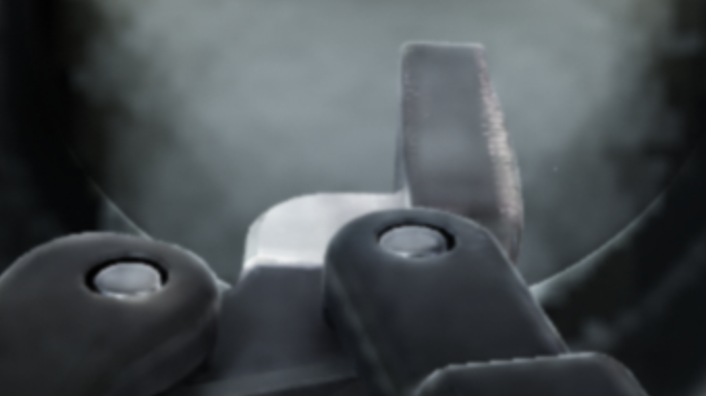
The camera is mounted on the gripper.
Query: Is the point at (667, 27) at a shallower depth than the point at (308, 382)? True or false?
Result: false
Query: Please compute the straight-line distance between the point at (667, 27) and the point at (30, 332). Measure in centimeters. Number only.
Result: 14.2
Query: Of the two, the point at (30, 332) and the point at (285, 152), which is closest to the camera?
Result: point at (30, 332)
